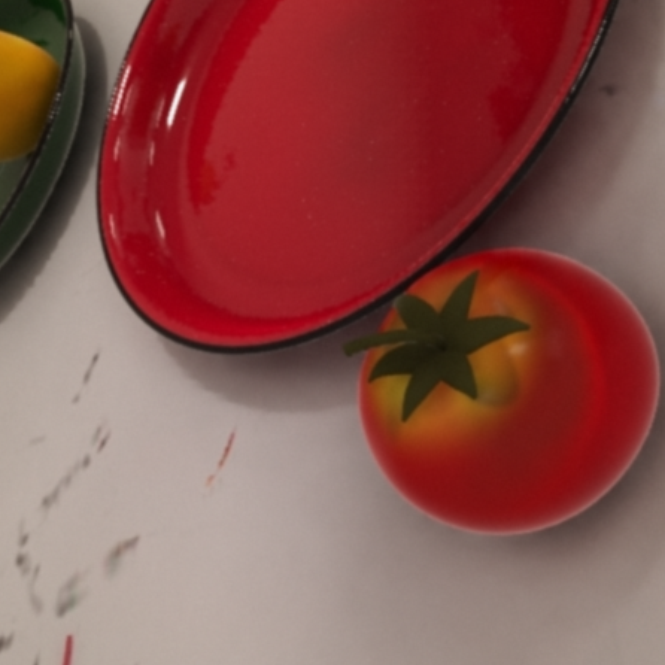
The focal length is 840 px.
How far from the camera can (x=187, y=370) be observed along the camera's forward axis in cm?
34.3

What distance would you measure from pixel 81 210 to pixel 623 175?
0.957ft

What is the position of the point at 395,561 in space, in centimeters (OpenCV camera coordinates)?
(1.9, 6.8, 24.9)

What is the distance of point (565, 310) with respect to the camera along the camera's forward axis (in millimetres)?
182

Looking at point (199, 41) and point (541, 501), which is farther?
point (199, 41)

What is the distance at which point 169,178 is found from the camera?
0.388m

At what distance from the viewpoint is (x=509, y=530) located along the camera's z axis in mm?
191

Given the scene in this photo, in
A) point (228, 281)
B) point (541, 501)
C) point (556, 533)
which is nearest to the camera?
point (541, 501)

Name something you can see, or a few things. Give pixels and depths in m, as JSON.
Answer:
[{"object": "red plate", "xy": [295, 106], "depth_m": 0.341}, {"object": "red fruit", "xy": [464, 369], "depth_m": 0.184}]

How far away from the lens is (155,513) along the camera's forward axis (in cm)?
32.7

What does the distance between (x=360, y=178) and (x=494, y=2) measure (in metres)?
0.077

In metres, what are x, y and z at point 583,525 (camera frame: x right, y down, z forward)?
(0.066, 0.051, 0.214)

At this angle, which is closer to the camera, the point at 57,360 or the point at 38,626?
the point at 38,626

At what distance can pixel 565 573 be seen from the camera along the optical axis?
0.213m

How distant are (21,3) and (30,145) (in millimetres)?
132

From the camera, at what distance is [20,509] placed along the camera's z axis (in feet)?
1.273

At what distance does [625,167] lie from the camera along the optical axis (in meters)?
0.241

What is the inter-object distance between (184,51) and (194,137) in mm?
48
